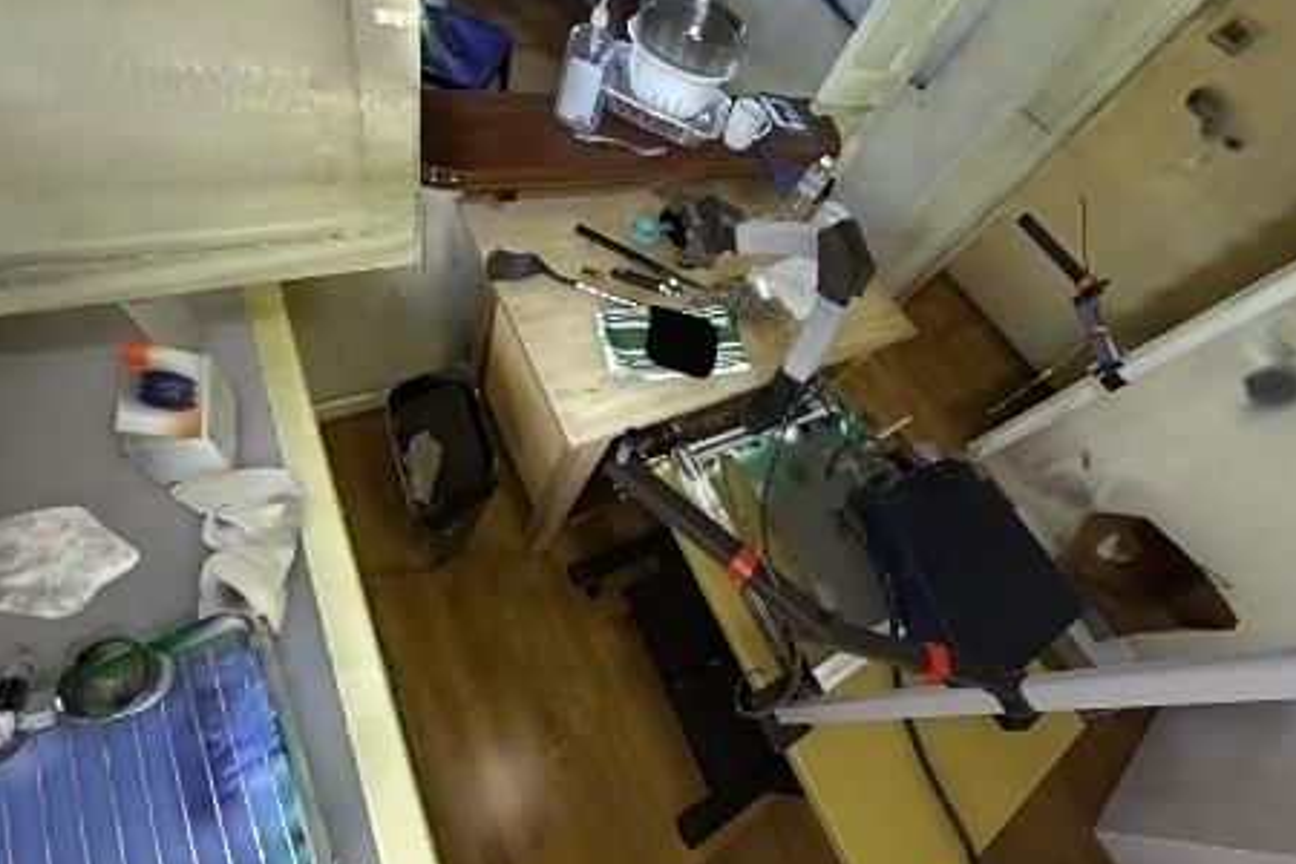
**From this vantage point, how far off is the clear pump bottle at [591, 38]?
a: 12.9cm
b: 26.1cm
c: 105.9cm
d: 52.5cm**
c

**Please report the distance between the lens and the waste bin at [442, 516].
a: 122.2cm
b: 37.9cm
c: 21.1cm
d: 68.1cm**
a

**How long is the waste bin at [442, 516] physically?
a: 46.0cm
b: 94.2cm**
a

